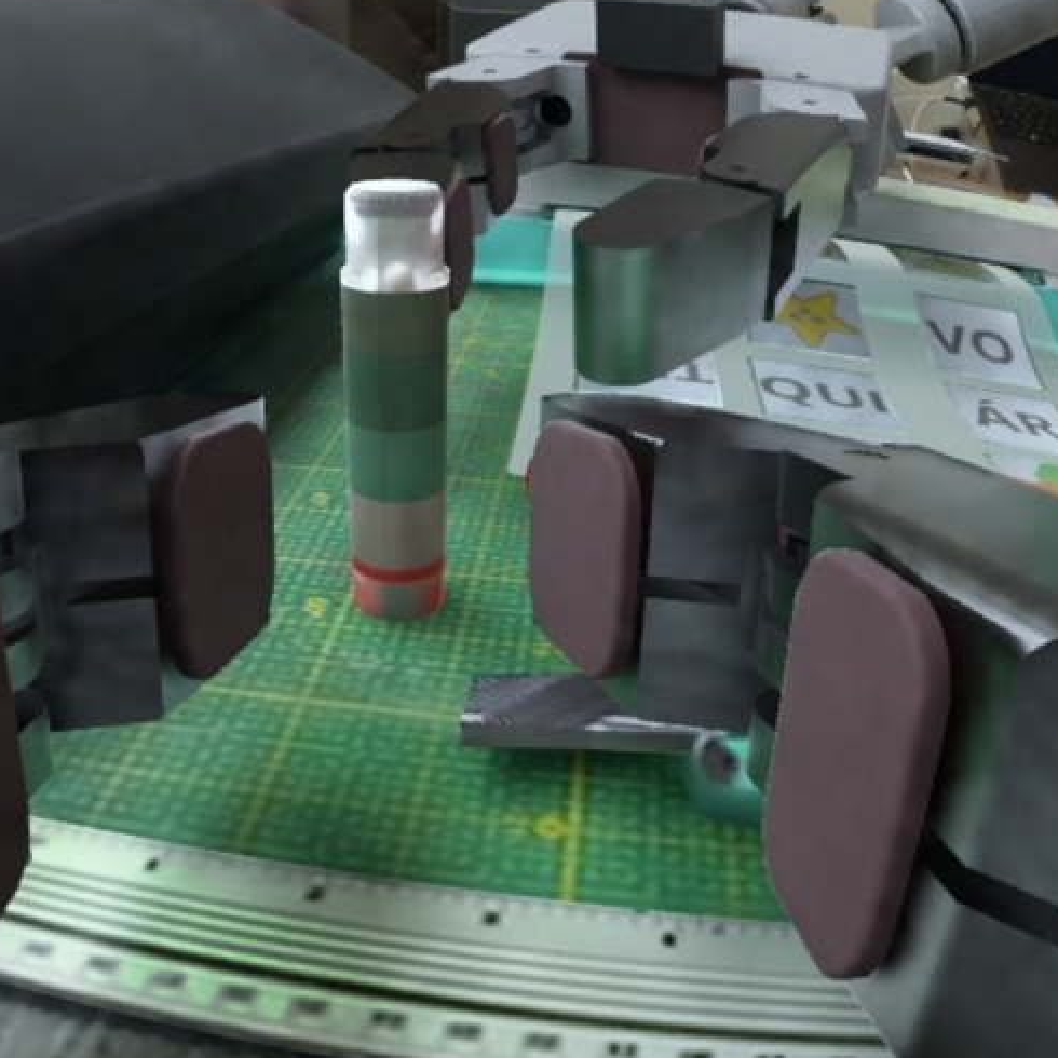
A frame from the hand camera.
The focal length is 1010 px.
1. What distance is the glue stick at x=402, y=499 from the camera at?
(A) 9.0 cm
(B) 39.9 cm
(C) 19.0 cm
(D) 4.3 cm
(C) 19.0 cm
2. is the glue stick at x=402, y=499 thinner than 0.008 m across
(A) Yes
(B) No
(B) No
